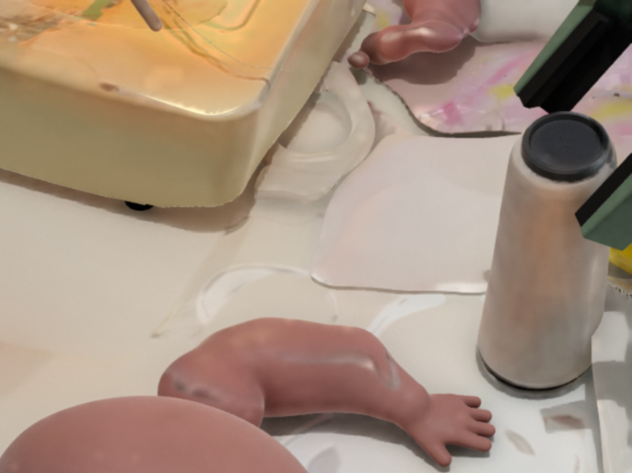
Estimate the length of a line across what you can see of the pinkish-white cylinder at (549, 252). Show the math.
Actual size ≈ 4.8 cm
Edge pixels: (494, 243), (608, 263)
Size in pixels = sqrt((608 - 494)^2 + (263 - 243)^2) = 116 px
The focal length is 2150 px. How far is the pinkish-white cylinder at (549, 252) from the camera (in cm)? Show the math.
Distance = focal length * actual size / size in pixels = 2150 * 4.8 / 116 = 89.0 cm
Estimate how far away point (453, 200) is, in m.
1.001
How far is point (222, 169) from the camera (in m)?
0.963
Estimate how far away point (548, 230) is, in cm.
85.5
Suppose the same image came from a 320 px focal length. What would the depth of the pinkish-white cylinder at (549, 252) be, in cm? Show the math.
Distance = focal length * actual size / size in pixels = 320 * 4.8 / 116 = 13.2 cm
